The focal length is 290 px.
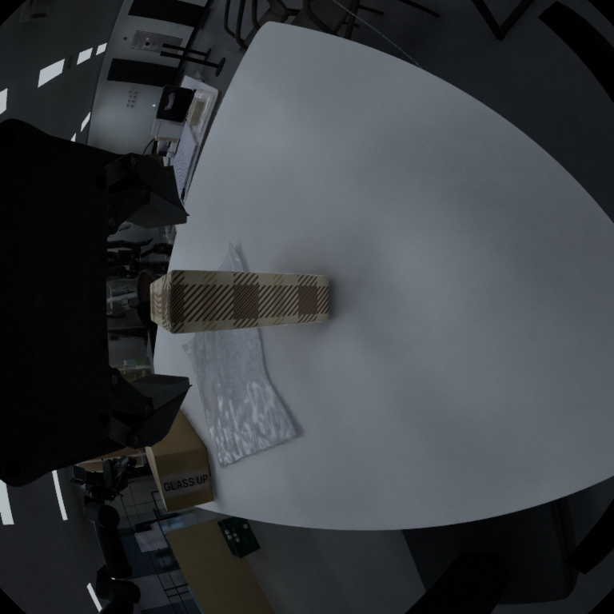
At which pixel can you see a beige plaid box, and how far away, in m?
[208, 309], 0.140 m

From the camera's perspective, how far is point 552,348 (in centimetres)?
8.4

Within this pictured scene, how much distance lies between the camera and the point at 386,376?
156 millimetres

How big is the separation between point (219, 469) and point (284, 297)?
1.330 feet

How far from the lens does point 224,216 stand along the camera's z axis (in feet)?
1.150

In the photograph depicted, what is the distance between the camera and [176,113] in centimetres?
109.6

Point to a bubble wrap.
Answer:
(253,400)

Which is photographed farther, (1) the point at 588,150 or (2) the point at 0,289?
(1) the point at 588,150

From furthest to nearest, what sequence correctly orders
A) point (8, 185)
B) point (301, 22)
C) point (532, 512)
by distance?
1. point (301, 22)
2. point (532, 512)
3. point (8, 185)

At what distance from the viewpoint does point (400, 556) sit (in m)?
0.994

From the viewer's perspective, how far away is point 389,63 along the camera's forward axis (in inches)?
5.33

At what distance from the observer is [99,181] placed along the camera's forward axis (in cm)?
6.4

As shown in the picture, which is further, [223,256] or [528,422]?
[223,256]

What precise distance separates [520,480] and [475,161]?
0.493 feet

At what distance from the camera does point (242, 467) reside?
335 millimetres

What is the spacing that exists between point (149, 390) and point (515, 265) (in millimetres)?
172

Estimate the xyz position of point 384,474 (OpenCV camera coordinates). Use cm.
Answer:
(4.8, 10.5, 15.4)

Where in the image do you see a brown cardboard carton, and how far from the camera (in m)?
[177,476], 0.424 m

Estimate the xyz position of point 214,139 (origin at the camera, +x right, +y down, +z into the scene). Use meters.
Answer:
(-0.154, -0.279, 0.404)

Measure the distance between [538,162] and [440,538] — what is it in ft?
3.358
